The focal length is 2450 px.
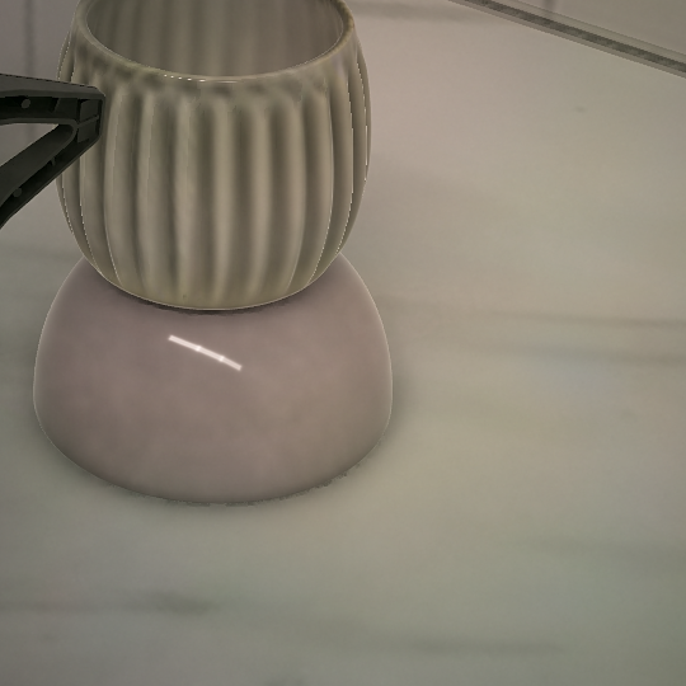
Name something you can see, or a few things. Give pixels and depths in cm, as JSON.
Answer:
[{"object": "small ribbed round pot", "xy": [197, 169], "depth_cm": 69.2}]

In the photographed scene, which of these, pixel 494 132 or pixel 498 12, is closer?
pixel 494 132

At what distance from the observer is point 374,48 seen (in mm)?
1002

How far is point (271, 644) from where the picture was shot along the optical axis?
0.689 meters

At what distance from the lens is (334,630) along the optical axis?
69.6 cm

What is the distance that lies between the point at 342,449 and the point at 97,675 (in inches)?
4.61

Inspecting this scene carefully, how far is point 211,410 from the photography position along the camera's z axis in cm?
72.8

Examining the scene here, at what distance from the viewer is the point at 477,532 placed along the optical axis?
2.418 ft

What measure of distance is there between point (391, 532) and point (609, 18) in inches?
15.26

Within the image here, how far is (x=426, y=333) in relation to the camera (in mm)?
827

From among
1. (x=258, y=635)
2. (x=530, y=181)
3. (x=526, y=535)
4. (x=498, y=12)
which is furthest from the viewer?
(x=498, y=12)

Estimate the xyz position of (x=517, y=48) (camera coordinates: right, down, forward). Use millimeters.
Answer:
(72, -121, 1009)

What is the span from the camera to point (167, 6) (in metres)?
0.755

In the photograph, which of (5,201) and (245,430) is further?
(245,430)

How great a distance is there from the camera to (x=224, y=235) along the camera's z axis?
0.701 m

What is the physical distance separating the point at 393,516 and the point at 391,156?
0.223 meters

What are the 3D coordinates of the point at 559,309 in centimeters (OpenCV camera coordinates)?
(7.5, -1.2, 84.4)

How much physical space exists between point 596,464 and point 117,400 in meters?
0.153
